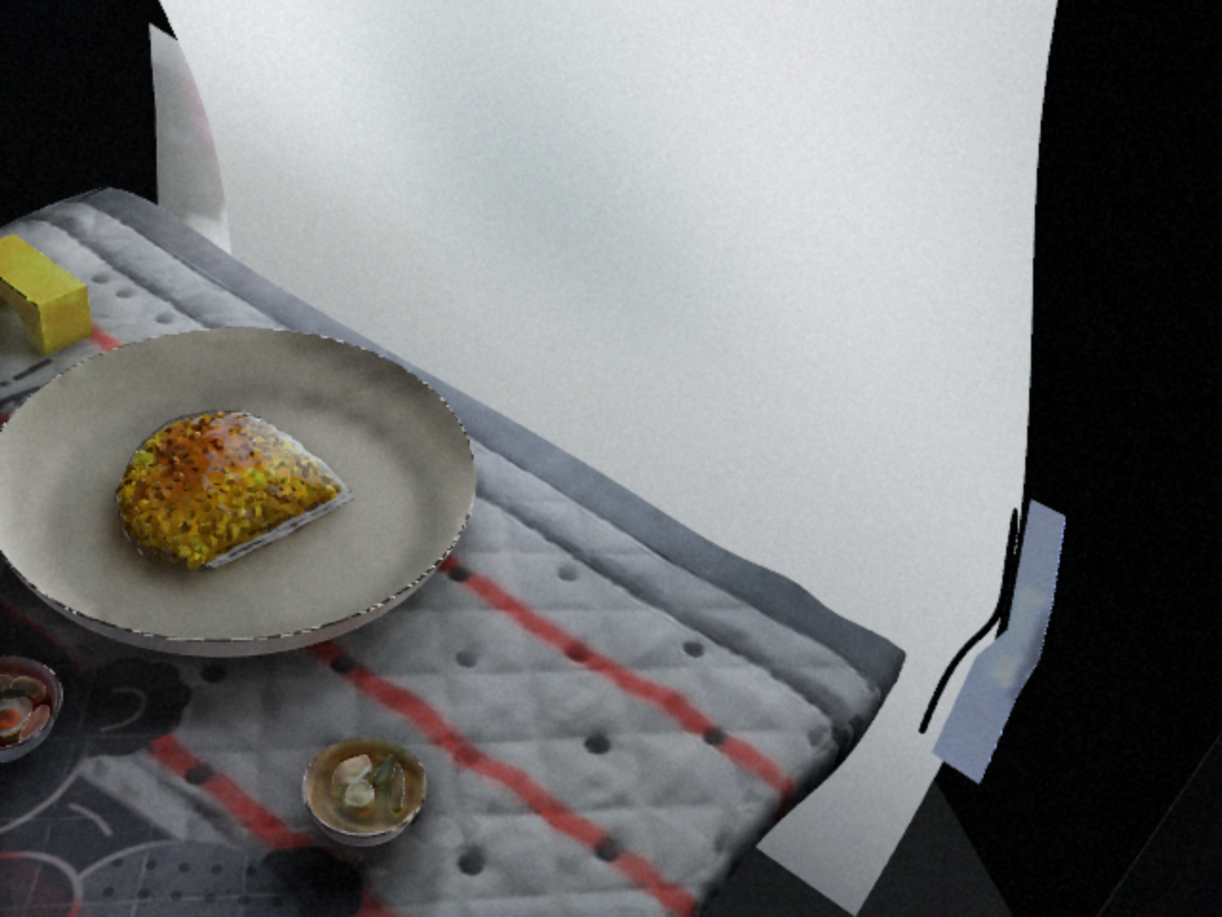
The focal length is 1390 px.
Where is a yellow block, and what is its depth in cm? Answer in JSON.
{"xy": [35, 279], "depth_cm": 65.8}
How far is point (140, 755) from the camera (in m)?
0.500
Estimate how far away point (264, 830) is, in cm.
48.4
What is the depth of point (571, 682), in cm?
55.3
